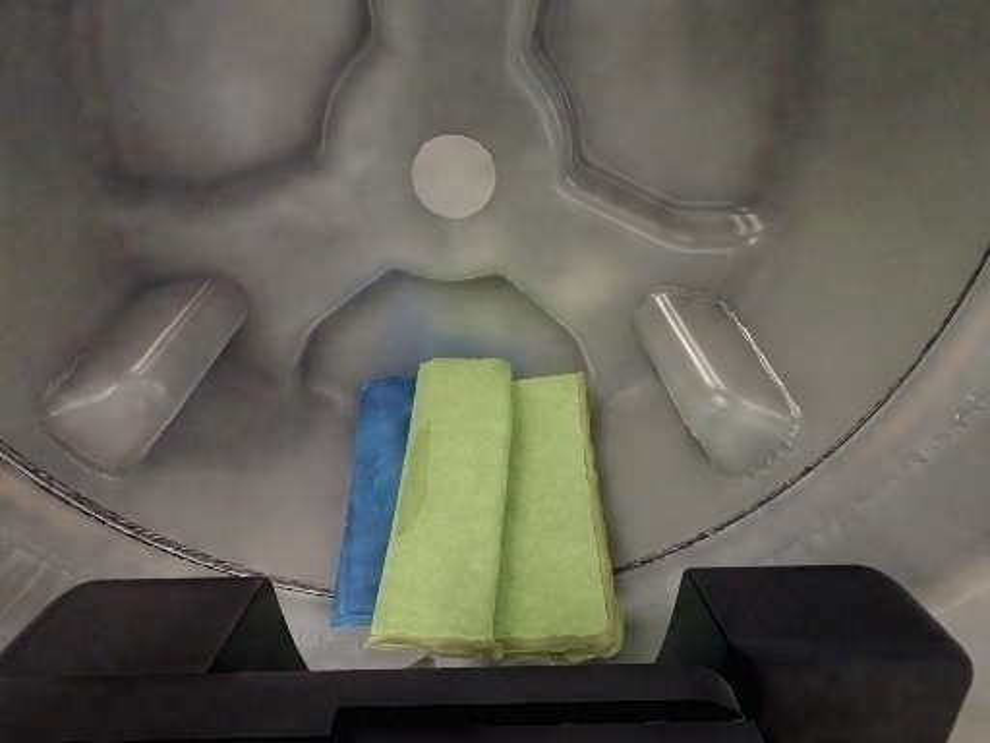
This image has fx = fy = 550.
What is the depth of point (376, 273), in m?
0.19
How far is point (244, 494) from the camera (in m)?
0.18
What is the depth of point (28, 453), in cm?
13.7
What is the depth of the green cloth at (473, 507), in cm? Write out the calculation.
True span ≈ 6.3 cm
Opposite edges: (398, 500), (603, 521)
Apparent span = sqrt((603 - 398)^2 + (521 - 500)^2) = 206 px
Distance from the camera = focal length * true span / apparent span = 550 * 6.3 / 206 = 16.8 cm
